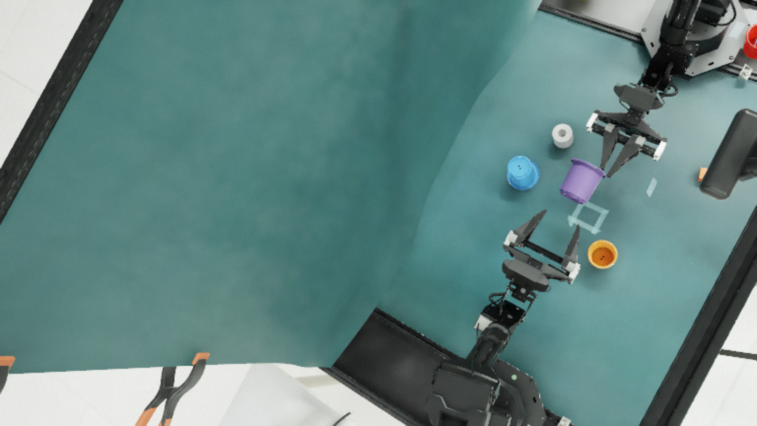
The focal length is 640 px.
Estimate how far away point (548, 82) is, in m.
1.53
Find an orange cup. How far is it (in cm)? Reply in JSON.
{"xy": [607, 247], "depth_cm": 139.7}
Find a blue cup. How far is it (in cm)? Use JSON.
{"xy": [518, 177], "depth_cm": 144.5}
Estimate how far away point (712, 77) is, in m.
1.42
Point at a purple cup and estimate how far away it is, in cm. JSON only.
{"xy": [584, 184], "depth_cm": 125.9}
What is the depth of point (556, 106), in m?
1.52
